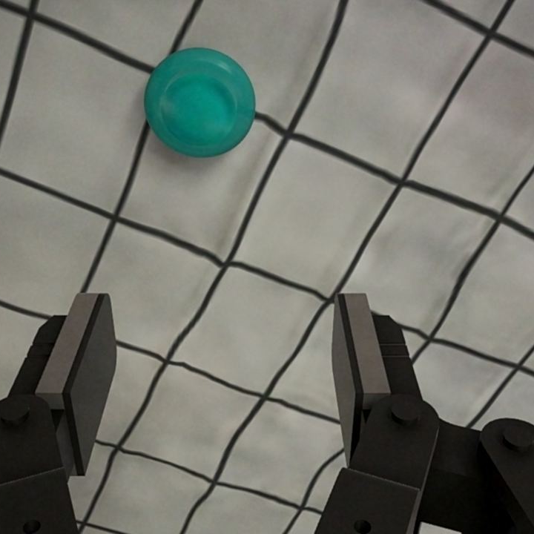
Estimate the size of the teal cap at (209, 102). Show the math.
True span ≈ 3.0 cm
Opposite edges: (144, 102), (255, 102)
Span in pixels = 255 - 144 = 111 px
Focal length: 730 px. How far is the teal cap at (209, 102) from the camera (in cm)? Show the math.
Distance = focal length × true span / span in pixels = 730 × 3.0 / 111 = 19.7 cm
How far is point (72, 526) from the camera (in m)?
0.103
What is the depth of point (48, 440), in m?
0.124
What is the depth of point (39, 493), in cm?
10.8
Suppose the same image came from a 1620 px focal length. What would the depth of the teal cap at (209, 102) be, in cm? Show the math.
Distance = focal length × true span / span in pixels = 1620 × 3.0 / 111 = 43.8 cm
